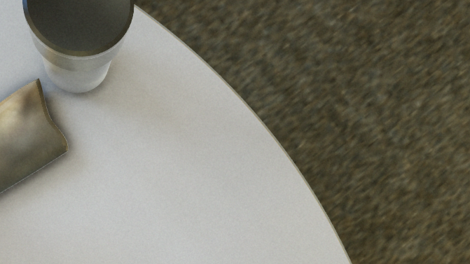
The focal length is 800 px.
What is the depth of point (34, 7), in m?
0.629
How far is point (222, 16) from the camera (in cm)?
161.6
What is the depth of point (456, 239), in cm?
169.1
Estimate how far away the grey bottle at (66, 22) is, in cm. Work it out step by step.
Real span ≈ 8.7 cm
Edges: (30, 34), (133, 0)
Span in pixels = √((133 - 30)² + (34 - 0)²) = 108 px
Depth = focal length × real span / span in pixels = 800 × 8.7 / 108 = 64.4 cm
